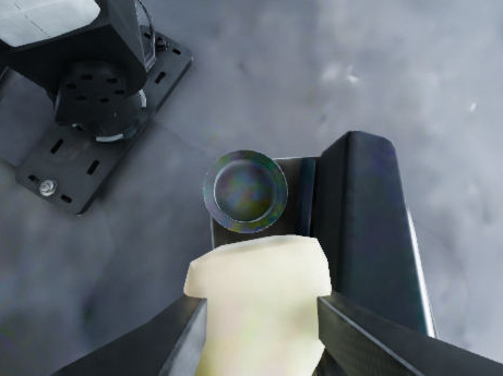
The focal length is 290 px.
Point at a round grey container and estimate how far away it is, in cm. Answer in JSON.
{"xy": [242, 182], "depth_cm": 15.2}
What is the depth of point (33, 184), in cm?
25.7
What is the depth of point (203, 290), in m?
0.070
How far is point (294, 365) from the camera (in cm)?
6.6
